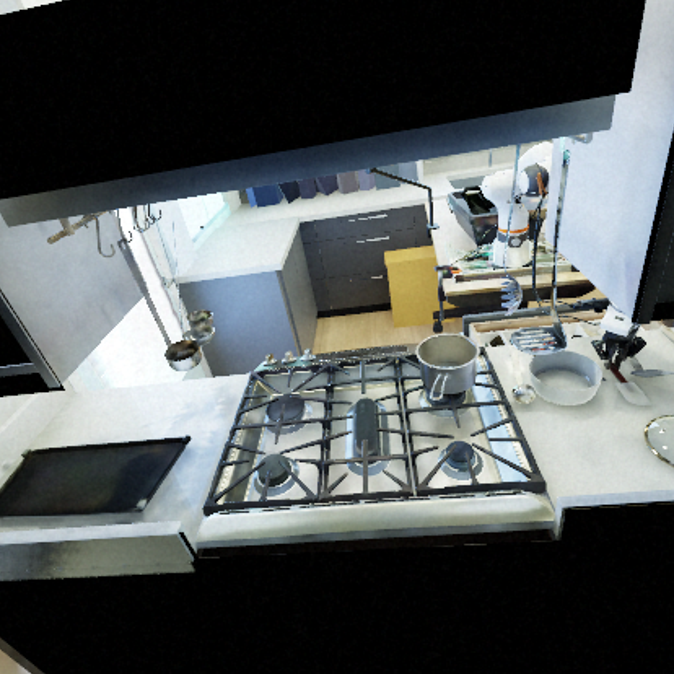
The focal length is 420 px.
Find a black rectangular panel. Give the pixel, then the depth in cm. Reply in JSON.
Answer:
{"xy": [137, 474], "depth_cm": 116.2}

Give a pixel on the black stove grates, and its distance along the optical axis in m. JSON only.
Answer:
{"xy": [539, 487], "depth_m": 0.904}

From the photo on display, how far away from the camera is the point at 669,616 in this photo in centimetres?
98.1

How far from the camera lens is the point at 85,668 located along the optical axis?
51.70 inches

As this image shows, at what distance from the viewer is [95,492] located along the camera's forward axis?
1.135 metres

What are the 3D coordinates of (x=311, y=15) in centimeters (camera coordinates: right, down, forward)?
(-2.4, -31.2, 39.4)

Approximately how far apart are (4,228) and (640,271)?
878 millimetres

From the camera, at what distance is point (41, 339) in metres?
0.651

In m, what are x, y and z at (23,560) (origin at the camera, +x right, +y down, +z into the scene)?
(-0.701, 0.500, 0.971)

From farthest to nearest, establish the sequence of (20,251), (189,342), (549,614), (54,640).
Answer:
1. (54,640)
2. (549,614)
3. (189,342)
4. (20,251)

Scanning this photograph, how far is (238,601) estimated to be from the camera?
3.418ft

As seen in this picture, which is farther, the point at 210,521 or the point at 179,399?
the point at 179,399

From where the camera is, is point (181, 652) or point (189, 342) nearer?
point (189, 342)

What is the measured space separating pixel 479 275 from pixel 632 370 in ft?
2.413

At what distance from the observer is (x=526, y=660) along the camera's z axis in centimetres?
113.8

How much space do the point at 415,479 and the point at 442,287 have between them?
1.058 meters

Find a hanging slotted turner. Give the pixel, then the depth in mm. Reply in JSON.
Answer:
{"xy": [559, 328], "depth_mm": 705}

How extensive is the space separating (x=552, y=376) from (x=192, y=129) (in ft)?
3.734

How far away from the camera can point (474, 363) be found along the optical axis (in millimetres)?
1135

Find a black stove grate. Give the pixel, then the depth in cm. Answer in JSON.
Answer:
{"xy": [362, 495], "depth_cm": 95.3}

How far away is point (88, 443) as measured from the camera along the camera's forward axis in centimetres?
132.3
